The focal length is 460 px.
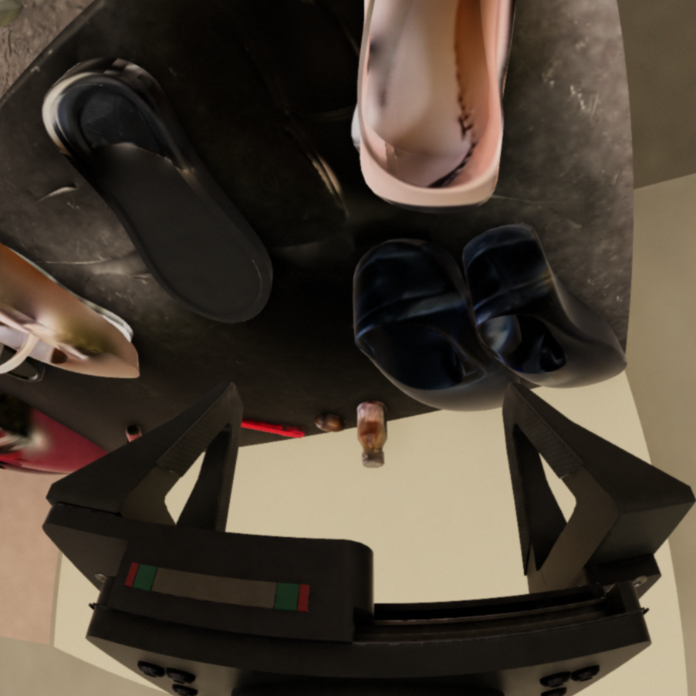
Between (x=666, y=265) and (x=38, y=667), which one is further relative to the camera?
(x=38, y=667)

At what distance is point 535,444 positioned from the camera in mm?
122

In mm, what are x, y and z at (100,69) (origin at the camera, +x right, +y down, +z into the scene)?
(-139, -149, 195)

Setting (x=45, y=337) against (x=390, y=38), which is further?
(x=45, y=337)

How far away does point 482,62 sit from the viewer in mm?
199

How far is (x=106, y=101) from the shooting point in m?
0.211

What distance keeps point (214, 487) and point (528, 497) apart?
98 mm

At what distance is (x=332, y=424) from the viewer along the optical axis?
588 mm

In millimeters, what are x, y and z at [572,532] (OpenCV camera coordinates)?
(54, 46, 97)

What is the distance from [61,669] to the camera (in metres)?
0.880

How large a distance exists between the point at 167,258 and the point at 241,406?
0.220m

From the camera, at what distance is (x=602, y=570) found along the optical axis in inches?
3.39

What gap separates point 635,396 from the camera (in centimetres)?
63.8

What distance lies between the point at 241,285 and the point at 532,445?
279mm

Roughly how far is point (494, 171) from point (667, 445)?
59.0 cm

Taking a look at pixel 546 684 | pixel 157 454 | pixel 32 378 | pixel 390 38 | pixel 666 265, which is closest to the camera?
pixel 546 684

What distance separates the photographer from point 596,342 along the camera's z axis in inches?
14.43
